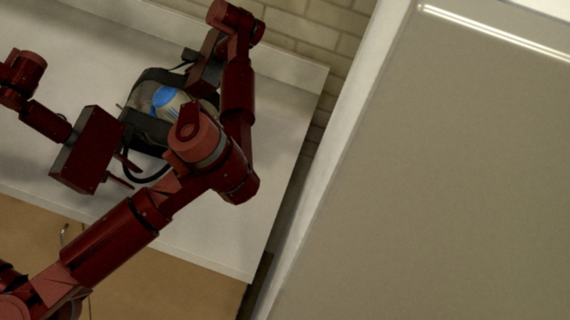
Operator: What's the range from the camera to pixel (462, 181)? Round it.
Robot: Close to 61 cm.
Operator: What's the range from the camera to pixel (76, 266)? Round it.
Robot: Close to 81 cm.
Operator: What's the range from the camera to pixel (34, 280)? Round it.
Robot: Close to 82 cm.
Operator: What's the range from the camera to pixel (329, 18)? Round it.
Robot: Close to 151 cm.
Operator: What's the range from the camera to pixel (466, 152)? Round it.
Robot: Close to 58 cm.
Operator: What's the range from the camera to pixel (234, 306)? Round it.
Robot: Close to 143 cm.
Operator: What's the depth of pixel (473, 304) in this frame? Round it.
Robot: Around 75 cm.
